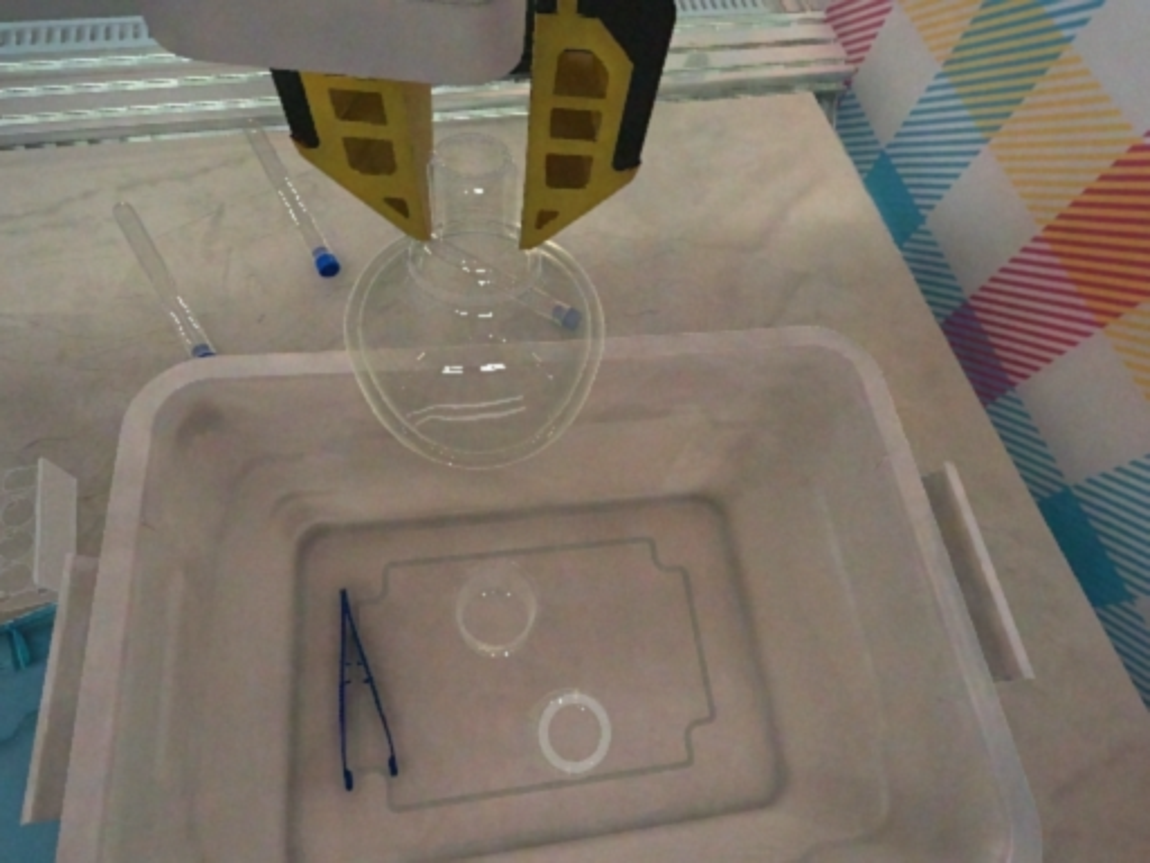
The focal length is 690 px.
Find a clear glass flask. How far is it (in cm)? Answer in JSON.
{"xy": [441, 380], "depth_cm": 18.0}
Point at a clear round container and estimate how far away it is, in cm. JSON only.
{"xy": [504, 603], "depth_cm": 42.1}
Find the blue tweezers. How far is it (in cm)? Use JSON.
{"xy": [344, 630], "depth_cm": 39.6}
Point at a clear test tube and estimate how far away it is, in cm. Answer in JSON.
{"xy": [299, 210], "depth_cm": 51.3}
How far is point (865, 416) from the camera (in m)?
0.31
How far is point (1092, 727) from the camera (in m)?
0.44
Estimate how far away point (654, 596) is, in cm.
43.7
